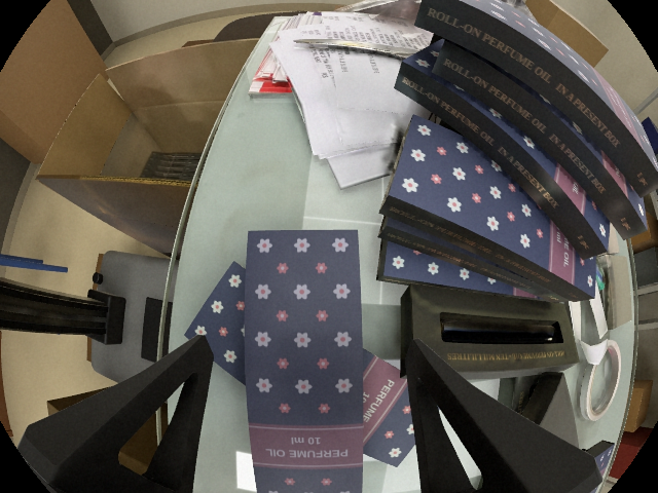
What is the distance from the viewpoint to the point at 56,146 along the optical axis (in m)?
0.303

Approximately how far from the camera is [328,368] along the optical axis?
0.385ft

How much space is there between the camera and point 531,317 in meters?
0.147

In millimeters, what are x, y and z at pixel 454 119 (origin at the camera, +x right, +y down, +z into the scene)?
(70, -71, 119)

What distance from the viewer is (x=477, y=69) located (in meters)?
0.087

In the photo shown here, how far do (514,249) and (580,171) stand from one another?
2.44 inches

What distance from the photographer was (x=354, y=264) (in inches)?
5.21

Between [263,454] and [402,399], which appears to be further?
[402,399]

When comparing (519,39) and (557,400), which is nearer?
(519,39)

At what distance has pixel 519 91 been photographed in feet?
0.269

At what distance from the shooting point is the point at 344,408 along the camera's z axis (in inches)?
4.39

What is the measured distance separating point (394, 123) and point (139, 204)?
0.390 metres

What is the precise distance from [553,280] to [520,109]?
0.102m

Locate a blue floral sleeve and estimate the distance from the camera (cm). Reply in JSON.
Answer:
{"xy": [292, 456], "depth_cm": 10.2}

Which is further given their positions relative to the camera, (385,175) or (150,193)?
(150,193)

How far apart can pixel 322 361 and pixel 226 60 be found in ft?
1.862

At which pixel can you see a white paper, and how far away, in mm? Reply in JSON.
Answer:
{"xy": [348, 173], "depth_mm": 198}

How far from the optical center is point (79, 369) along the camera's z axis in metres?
0.717

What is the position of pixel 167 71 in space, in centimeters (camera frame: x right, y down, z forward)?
(-37.4, -40.5, 41.1)
